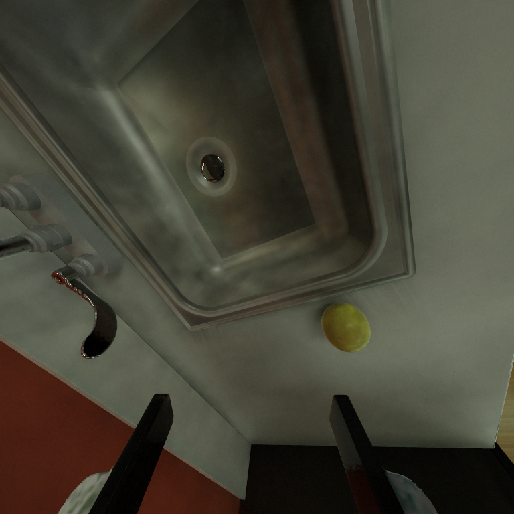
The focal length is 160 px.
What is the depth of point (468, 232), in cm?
17.8
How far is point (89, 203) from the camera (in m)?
0.220
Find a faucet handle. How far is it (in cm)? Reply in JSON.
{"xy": [102, 326], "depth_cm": 21.4}
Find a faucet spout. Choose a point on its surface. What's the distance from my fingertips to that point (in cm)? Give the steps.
Where the fingertips would meet: at (251, 378), depth ≈ 10.1 cm
Faucet spout: at (16, 245), depth ≈ 18.1 cm
Ahead = object depth - fingertip depth = 18.1 - 10.1 = 8.0 cm
Right of the fingertips ≈ -26.2 cm
Down from the fingertips ≈ -8.7 cm
Total distance = √(ahead² + right² + down²) = √(8.0² + (-26.2)² + (-8.7)²) = 28.7 cm
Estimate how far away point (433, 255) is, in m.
0.194
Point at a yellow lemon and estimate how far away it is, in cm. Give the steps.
Position in the image: (342, 333)
Opposite edges: (330, 342), (361, 311)
Apparent span = √((361 - 330)² + (342 - 311)²) = 44 px
Actual span ≈ 5.5 cm
Depth = focal length · actual span / apparent span = 160 · 5.5 / 44 = 20.0 cm
